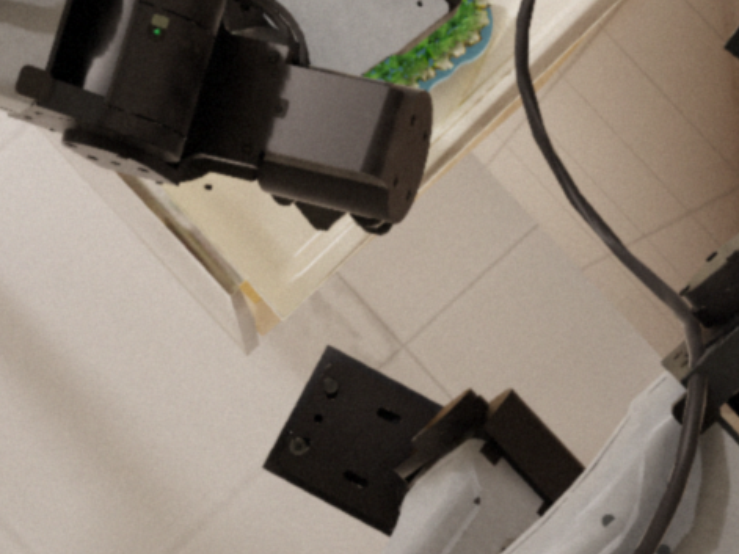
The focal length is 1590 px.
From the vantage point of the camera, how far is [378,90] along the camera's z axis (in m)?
0.616

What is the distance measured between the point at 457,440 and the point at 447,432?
10 millimetres

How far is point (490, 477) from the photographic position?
0.740 metres

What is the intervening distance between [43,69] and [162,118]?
4.8 centimetres

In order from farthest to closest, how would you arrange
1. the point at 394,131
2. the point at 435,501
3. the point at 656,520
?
the point at 435,501 → the point at 394,131 → the point at 656,520

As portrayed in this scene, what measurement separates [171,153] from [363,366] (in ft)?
1.126

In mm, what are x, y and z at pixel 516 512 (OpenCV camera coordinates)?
(68, 109, 737)

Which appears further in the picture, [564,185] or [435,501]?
[435,501]

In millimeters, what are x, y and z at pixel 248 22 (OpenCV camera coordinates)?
(-57, -120, 748)

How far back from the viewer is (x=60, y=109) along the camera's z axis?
568 millimetres

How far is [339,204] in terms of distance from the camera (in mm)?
649

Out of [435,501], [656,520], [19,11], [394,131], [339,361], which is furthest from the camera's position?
[339,361]

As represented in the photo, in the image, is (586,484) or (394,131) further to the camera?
(394,131)

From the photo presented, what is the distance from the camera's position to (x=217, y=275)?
3.096ft

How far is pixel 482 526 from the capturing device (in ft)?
2.339

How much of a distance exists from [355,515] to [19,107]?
40.3cm

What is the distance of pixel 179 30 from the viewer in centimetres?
58.6

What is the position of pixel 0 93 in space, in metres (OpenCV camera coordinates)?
(-0.133, -0.066, 0.566)

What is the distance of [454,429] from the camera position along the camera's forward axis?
2.576 ft

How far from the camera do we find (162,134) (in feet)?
1.924

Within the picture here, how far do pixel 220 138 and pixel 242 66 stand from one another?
30 millimetres

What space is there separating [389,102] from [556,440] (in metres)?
0.246

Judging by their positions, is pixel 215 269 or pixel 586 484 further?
pixel 215 269
